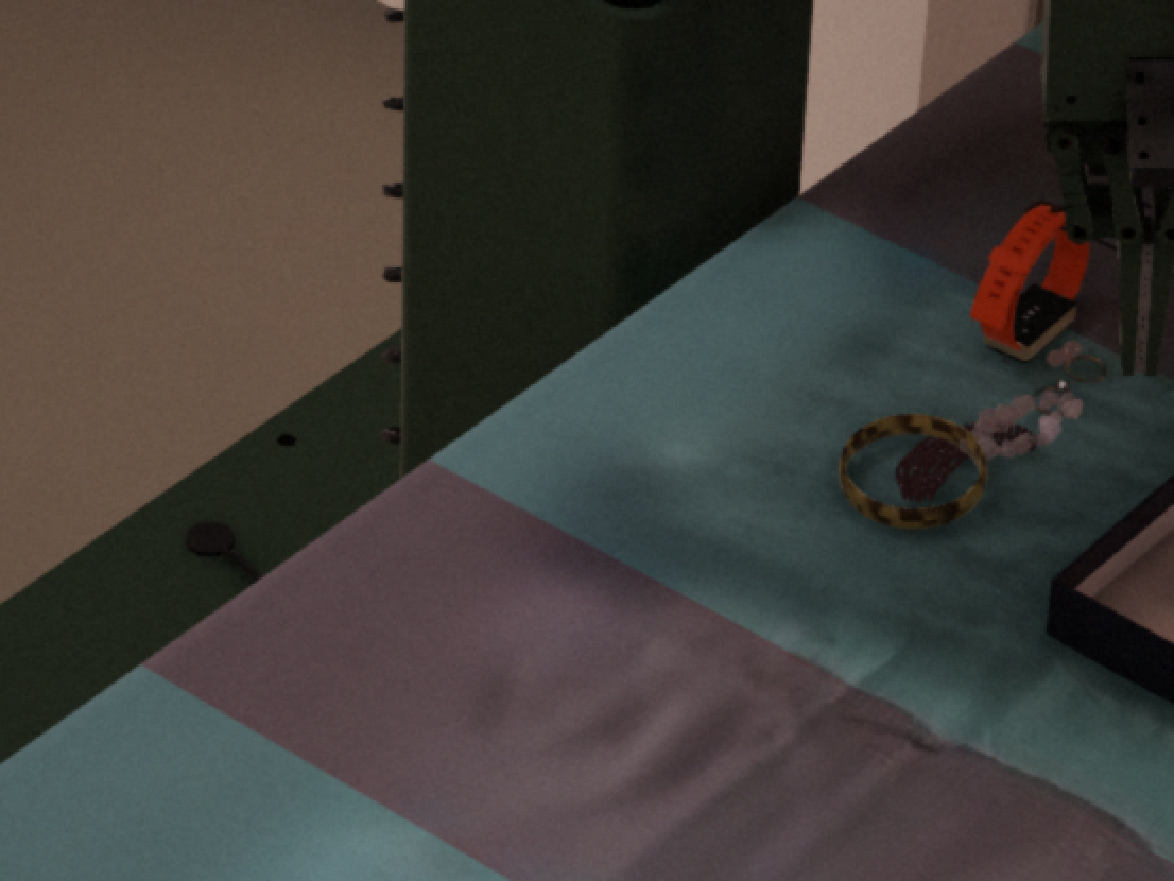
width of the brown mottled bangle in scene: 6 cm.
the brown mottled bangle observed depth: 197 cm.
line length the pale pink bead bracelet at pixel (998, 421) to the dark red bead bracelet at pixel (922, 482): 5 cm.
